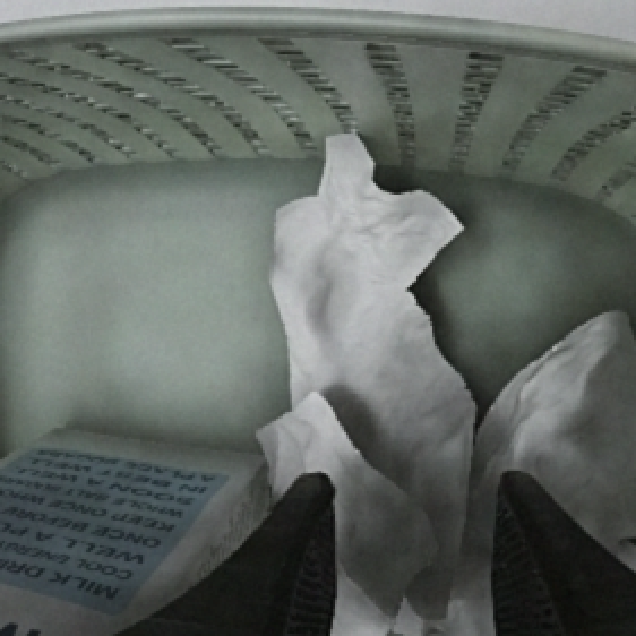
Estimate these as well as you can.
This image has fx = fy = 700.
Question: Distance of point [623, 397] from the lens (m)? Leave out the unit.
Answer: 0.132

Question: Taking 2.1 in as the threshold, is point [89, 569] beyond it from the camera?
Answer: yes

